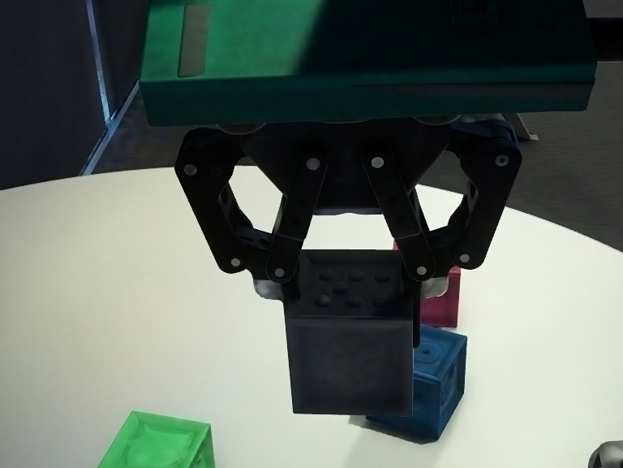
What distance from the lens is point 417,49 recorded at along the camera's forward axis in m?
0.296

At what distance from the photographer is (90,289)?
2.848 feet

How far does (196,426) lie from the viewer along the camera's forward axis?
2.113 feet

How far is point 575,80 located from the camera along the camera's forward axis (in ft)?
0.962

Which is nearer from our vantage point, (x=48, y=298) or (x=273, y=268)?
(x=273, y=268)

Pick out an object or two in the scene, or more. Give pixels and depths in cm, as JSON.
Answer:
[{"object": "gray block", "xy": [361, 300], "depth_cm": 44.5}]

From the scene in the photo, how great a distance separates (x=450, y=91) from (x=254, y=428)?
0.463 m

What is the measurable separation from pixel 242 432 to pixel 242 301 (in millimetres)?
156

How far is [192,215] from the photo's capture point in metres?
0.967

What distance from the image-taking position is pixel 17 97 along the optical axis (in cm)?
213.5

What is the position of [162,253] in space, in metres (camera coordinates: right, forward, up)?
(-0.132, 0.912, -0.018)

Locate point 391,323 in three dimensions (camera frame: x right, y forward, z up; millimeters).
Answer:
(33, 428, -37)

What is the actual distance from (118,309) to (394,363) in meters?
0.443

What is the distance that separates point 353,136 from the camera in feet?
1.323

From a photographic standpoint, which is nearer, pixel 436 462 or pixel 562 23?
pixel 562 23

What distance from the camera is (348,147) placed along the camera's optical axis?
1.332 feet

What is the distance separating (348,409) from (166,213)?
546 mm

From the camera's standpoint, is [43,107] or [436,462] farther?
[43,107]
